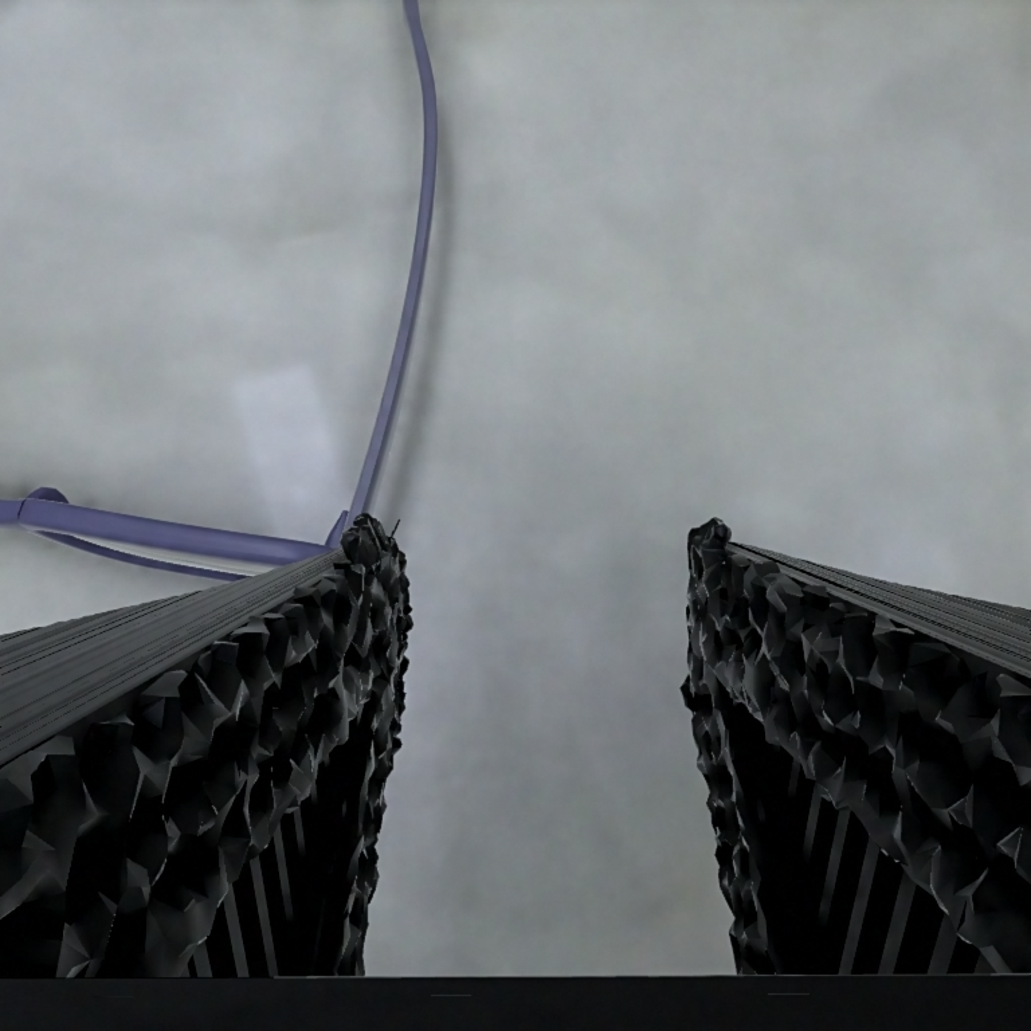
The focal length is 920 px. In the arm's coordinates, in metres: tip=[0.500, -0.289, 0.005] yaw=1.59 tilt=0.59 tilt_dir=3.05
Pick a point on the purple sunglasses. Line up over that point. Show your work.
Purple sunglasses: pixel (189, 556)
Spot straight below the gripper: (496, 613)
Gap right in the image ≈ -0.061 m
Gap up in the image ≈ 0.010 m
Image right, in the arm's axes = (cos(yaw), sin(yaw)) = (cos(1.59), sin(1.59)) = (-0.019, 1.000)
Image up, in the arm's axes = (-sin(yaw), cos(yaw)) = (-1.000, -0.019)
Move = gap right × image right + gap up × image up = -0.061 × (-0.019, 1.000) + 0.010 × (-1.000, -0.019) = (-0.009, -0.061) m
New position = tip + move = (0.500, -0.289) + (-0.009, -0.061) = (0.491, -0.350) m
Distance to move = √((-0.009)² + (-0.061)²) = 0.062 m
Already lined up (within 0.02 m)? 0.062 ≥ 0.02, so no
